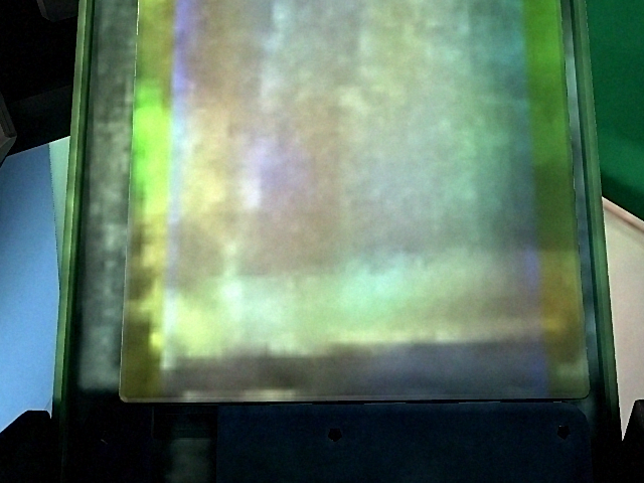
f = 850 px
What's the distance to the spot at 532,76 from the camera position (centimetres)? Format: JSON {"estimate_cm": 12.9}
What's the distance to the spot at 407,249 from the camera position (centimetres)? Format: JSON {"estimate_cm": 12.3}
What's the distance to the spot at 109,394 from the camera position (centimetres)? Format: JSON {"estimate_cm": 12.3}
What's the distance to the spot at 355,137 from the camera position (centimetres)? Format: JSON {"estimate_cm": 12.7}
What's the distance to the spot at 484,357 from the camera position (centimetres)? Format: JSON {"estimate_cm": 11.9}
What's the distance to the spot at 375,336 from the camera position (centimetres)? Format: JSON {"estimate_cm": 12.0}
